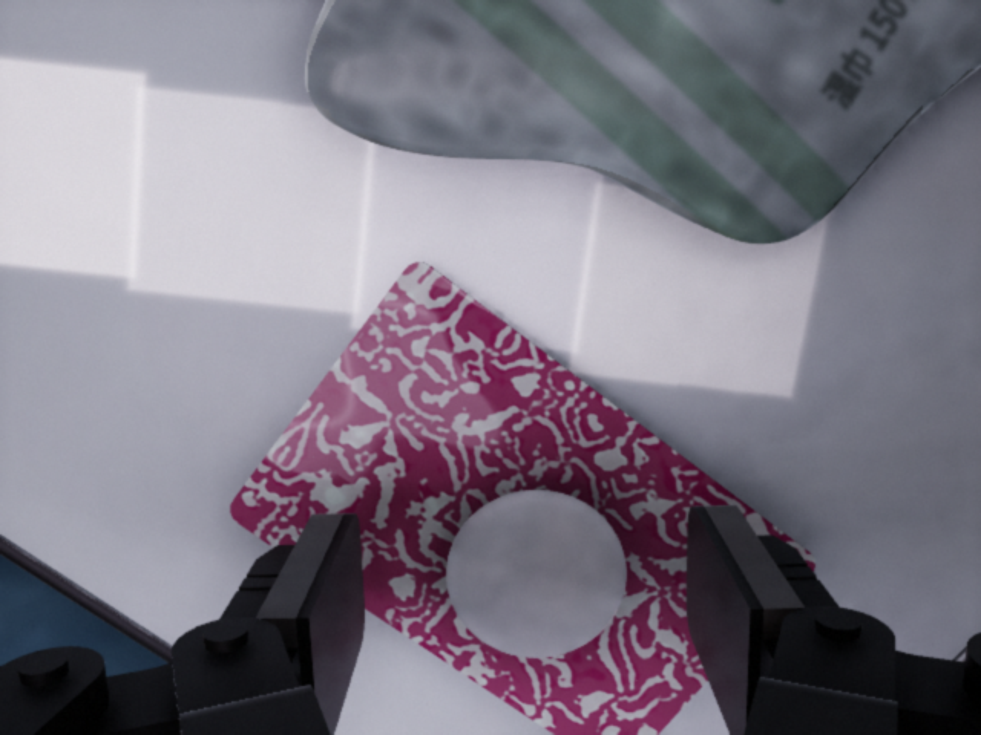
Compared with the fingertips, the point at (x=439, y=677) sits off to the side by 1.5 cm left.
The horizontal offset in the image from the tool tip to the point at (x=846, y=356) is 5.4 cm right.
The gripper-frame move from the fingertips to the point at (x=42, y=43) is 7.5 cm left, 8.1 cm up and 1.7 cm forward.
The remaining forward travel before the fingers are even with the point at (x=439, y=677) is 1.8 cm.
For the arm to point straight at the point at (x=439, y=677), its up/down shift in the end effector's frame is 2.9 cm down.
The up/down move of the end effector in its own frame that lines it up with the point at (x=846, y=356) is 3.1 cm up.
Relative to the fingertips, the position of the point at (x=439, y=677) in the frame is lower.
